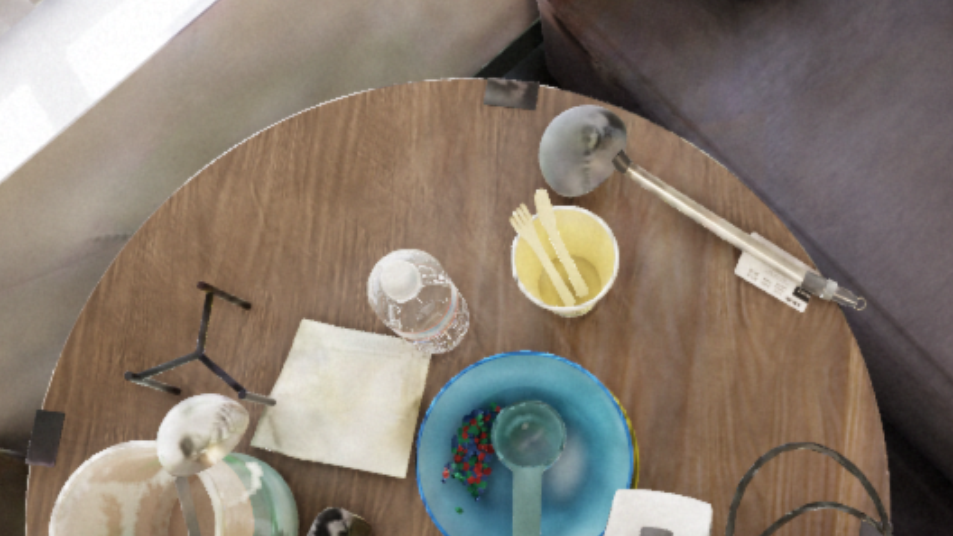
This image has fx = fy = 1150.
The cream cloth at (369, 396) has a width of 128 mm.
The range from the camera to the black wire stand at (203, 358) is 959 mm.
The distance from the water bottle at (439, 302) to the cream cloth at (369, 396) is 178 mm.
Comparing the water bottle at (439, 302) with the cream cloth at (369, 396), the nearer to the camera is the water bottle.
